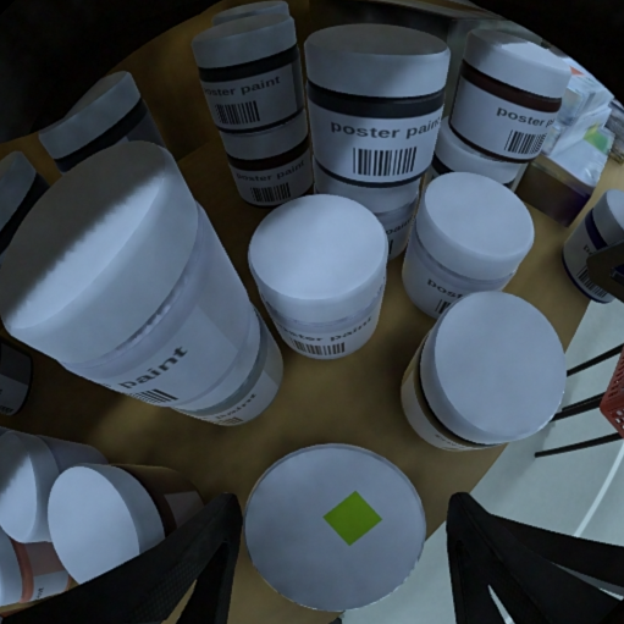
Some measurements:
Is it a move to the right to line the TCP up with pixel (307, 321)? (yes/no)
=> No.
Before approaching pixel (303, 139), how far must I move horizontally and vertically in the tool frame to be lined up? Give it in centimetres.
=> Shift 2 centimetres left and 13 centimetres up.
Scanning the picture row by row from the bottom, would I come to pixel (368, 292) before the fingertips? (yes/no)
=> No.
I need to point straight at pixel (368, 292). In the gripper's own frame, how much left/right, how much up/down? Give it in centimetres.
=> Go 1 centimetre right and 6 centimetres up.
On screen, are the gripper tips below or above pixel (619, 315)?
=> The gripper tips appear below pixel (619, 315) in the frame.
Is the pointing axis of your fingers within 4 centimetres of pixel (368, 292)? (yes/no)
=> No.
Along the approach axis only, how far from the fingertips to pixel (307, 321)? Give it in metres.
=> 0.03 metres or so.
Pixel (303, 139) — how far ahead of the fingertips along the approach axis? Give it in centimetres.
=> 11 centimetres or so.
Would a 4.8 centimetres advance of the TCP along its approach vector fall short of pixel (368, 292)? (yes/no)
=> No.
